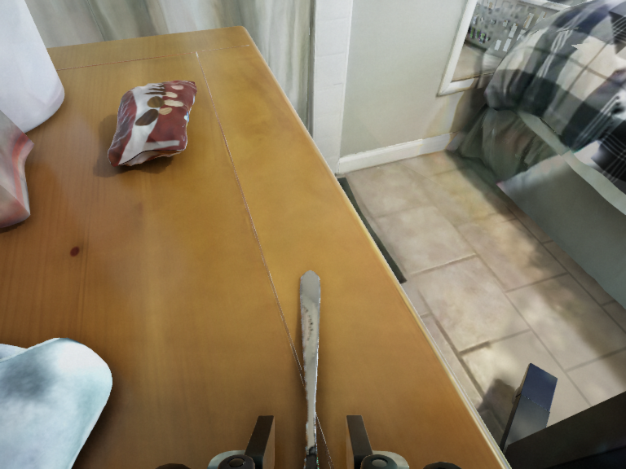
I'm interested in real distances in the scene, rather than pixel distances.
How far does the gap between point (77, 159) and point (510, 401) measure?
3.884 ft

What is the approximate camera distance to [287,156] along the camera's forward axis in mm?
325

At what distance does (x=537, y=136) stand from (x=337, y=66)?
2.534 feet

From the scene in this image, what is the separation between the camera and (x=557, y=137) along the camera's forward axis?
1.16m

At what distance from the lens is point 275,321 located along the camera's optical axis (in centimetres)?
21.7

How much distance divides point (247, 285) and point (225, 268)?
0.02 m

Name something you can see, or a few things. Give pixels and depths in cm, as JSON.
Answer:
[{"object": "snack wrapper", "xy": [144, 124], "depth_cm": 29.9}]

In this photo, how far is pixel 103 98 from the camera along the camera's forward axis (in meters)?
0.39

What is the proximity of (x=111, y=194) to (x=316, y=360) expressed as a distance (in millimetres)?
222

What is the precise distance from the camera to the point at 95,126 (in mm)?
353

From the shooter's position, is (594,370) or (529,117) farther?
(529,117)

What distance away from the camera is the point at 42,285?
232 mm

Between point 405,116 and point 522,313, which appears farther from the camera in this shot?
point 405,116

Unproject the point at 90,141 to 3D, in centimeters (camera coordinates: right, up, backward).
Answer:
(-21.6, 9.1, -33.7)

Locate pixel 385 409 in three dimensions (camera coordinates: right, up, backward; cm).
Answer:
(3.8, -9.4, -18.5)

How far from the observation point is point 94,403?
0.550 feet

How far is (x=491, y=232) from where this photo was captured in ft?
4.67
